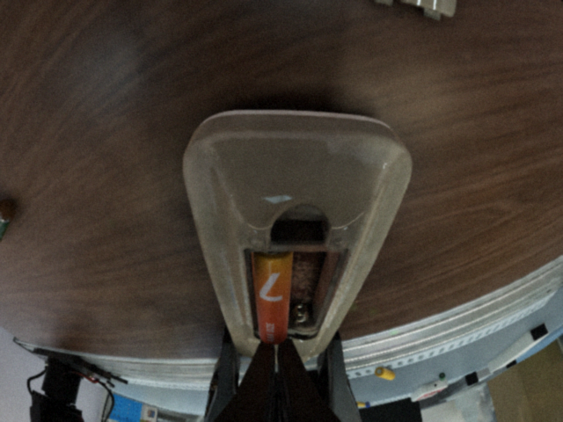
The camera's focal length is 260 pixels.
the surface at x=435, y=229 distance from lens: 8.9 centimetres
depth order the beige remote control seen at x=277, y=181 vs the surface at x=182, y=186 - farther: the surface at x=182, y=186
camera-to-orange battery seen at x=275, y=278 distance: 6.5 centimetres
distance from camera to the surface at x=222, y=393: 11.4 centimetres
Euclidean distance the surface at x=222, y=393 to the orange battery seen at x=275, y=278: 9.8 centimetres
